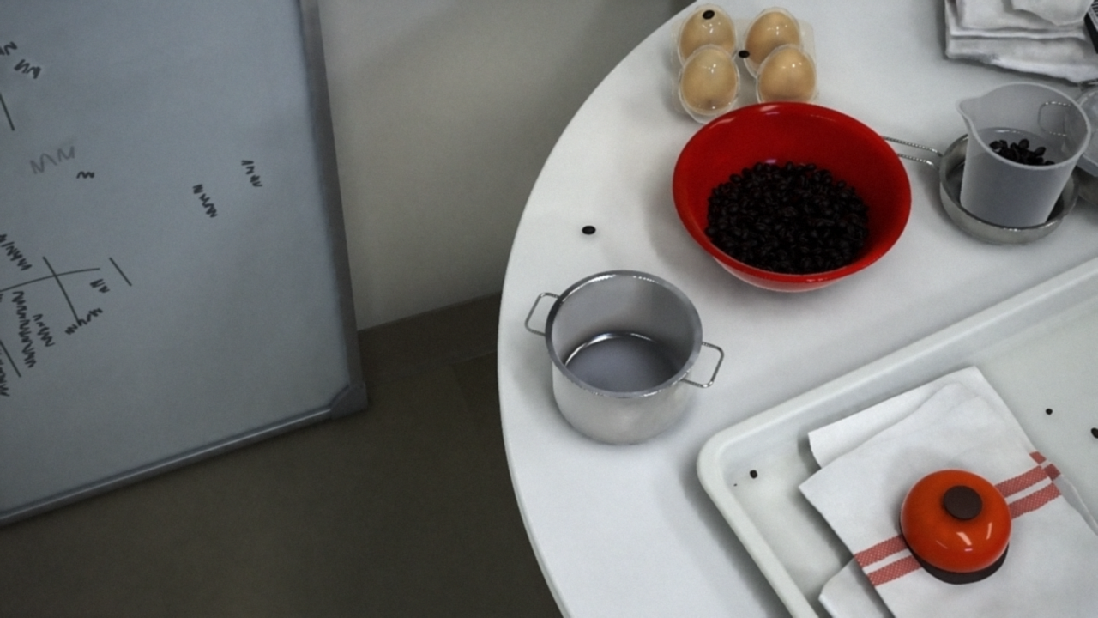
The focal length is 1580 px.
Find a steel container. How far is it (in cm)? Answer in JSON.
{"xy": [618, 396], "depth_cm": 98.1}
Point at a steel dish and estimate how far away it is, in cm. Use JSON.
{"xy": [950, 163], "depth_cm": 116.6}
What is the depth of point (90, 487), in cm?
185.5
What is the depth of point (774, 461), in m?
1.021
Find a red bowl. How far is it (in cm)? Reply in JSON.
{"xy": [753, 127], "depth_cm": 114.4}
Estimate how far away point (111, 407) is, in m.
1.773
